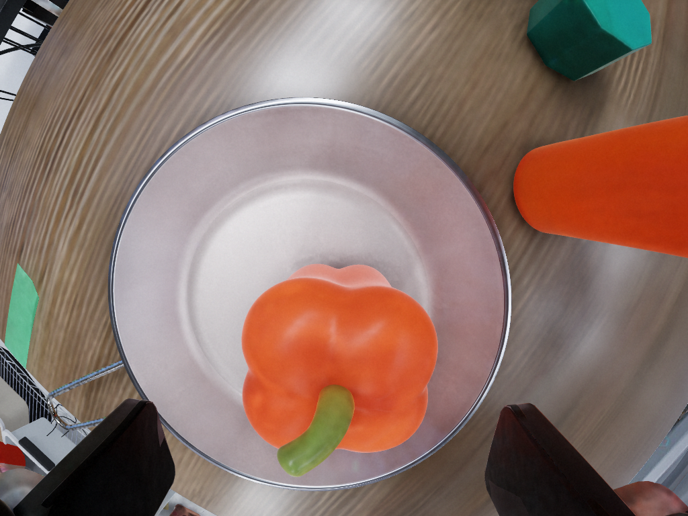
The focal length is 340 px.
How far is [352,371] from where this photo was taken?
6.5 centimetres

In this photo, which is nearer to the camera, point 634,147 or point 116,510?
point 116,510

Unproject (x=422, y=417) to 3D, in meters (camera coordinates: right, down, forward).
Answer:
(0.019, 0.038, 0.075)

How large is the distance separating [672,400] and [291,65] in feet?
0.911

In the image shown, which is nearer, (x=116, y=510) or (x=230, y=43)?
(x=116, y=510)

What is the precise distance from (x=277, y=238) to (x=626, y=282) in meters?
0.157

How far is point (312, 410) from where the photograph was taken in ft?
0.224

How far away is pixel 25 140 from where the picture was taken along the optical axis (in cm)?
11.7

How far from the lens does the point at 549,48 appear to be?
0.102 meters

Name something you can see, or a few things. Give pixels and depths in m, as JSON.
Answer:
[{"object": "red-orange artificial pepper", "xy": [322, 330], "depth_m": 0.066}]

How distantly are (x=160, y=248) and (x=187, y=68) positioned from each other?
0.073 m

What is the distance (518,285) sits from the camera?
0.406ft

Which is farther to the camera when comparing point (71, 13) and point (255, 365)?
point (71, 13)

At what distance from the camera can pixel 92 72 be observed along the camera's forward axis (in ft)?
0.371

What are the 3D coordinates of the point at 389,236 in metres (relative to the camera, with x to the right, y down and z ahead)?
(0.016, -0.007, 0.121)

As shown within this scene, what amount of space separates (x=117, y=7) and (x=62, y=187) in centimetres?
9.1

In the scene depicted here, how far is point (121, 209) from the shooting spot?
122 mm

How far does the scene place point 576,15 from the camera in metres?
0.078
